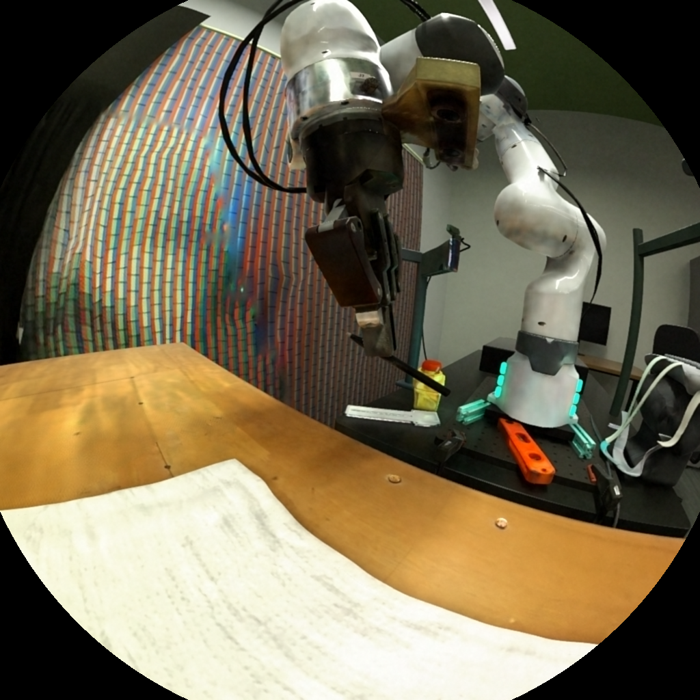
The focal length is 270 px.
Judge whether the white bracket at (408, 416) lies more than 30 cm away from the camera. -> yes
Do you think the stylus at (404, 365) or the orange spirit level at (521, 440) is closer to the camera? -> the stylus
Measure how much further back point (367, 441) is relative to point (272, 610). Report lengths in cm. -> 32.2 cm
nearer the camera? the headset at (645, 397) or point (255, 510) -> point (255, 510)
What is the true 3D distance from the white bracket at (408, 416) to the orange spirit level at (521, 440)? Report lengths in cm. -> 20.0 cm
